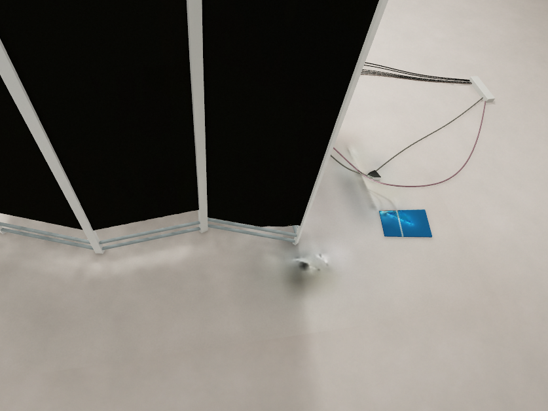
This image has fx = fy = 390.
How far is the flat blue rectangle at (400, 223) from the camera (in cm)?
218.2
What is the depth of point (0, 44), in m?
1.000
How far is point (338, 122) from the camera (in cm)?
130.5
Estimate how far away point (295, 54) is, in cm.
113.4
